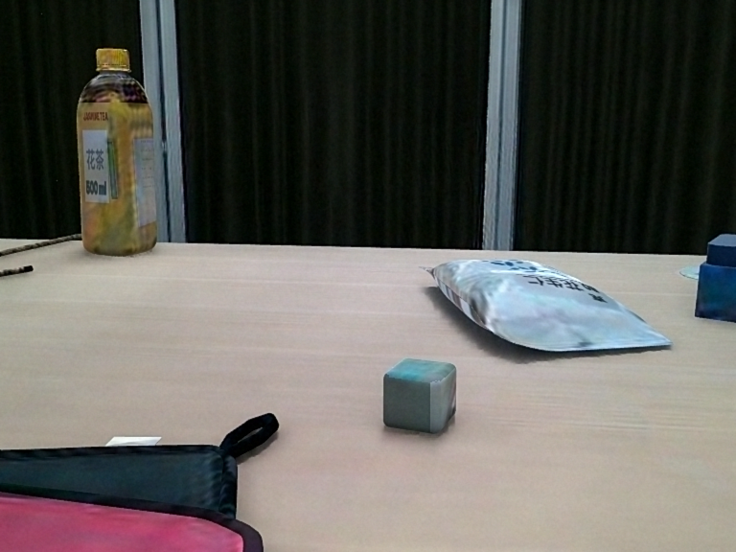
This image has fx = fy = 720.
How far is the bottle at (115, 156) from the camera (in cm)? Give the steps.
Real size ≈ 18.1 cm
Edges: (112, 70), (119, 256)
Apparent size = √((119 - 112)² + (256 - 70)²) = 186 px
Depth = focal length · real size / apparent size = 720 · 18.1 / 186 = 70.1 cm
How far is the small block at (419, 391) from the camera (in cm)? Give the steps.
Real size ≈ 3.2 cm
Edges: (419, 359), (419, 432)
Apparent size = 432 - 359 = 73 px
Depth = focal length · real size / apparent size = 720 · 3.2 / 73 = 31.6 cm
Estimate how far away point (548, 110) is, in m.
1.090
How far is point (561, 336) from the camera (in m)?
0.412
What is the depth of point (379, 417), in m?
0.320
